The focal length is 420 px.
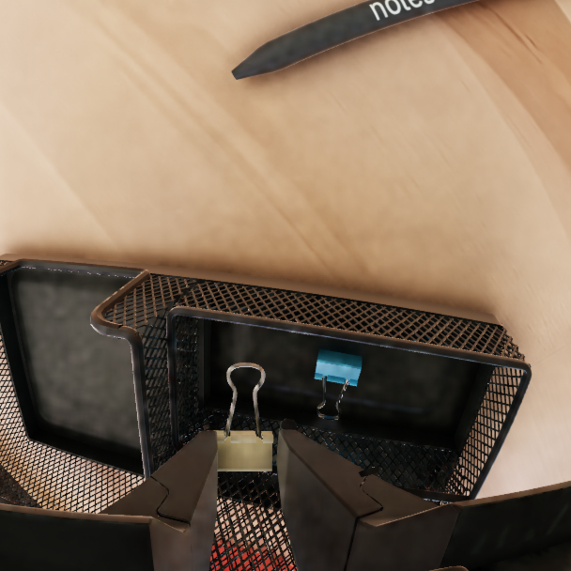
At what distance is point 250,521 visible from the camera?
4.03 inches

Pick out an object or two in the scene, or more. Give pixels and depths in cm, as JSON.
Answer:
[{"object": "black mesh organizer", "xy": [73, 367], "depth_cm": 16.8}, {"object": "blue fastener", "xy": [331, 360], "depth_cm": 14.0}, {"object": "black pen", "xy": [367, 12], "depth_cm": 10.3}]

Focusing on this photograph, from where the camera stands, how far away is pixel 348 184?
0.428 feet

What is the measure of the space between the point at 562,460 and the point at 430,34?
0.557ft

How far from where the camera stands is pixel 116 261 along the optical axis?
15.0 centimetres

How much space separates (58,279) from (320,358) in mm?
109

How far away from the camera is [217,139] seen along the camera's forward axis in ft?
0.43

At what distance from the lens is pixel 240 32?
0.392 ft

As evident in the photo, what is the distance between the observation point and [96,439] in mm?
182

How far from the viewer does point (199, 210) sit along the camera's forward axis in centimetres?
14.1

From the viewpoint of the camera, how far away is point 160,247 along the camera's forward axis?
0.15 metres

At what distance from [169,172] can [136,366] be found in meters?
0.07

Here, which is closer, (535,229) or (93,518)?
(93,518)

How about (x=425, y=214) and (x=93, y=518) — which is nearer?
(x=93, y=518)

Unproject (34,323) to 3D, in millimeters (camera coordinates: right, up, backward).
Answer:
(-112, -15, -164)

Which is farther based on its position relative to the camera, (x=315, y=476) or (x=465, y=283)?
(x=465, y=283)

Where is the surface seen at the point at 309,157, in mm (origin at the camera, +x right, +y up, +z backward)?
(8, 40, -130)
